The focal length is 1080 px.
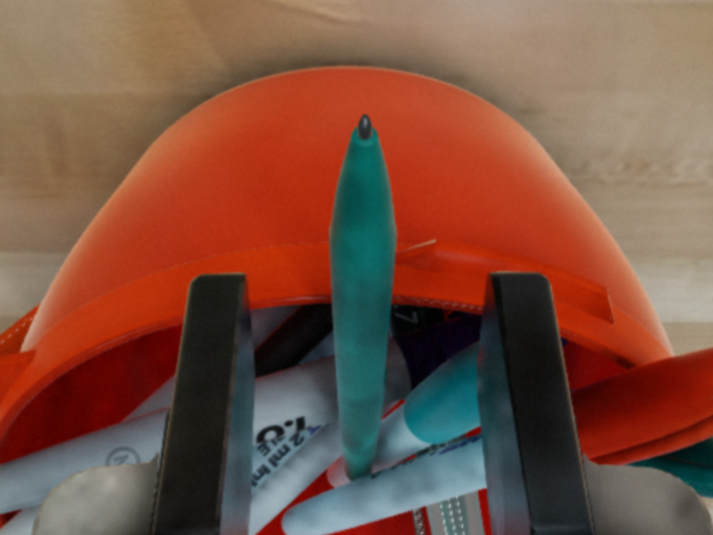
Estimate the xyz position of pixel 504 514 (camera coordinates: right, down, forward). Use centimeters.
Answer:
(1.6, 2.7, 11.9)

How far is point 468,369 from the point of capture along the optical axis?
0.553 feet

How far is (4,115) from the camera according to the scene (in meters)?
0.241

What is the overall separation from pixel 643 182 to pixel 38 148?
0.141 meters

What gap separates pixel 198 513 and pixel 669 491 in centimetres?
4.7

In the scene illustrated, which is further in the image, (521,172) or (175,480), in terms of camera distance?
(521,172)

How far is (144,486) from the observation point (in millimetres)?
110

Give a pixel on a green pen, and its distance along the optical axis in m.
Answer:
(352,312), 0.143 m

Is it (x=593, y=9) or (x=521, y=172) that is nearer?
(x=521, y=172)

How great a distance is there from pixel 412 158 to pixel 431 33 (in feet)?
0.158

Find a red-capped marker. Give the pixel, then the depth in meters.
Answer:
(459, 467), 0.199 meters

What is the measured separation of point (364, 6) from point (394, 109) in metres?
0.029

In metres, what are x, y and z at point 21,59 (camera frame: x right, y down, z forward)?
(-0.071, -0.044, 0.229)

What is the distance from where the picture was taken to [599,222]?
0.687 feet

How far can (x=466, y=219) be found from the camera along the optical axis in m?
0.177

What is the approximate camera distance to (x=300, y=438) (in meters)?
0.239

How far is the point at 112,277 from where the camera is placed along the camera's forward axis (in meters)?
0.180

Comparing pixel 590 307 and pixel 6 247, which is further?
pixel 6 247

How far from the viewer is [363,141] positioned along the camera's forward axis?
10.9 cm
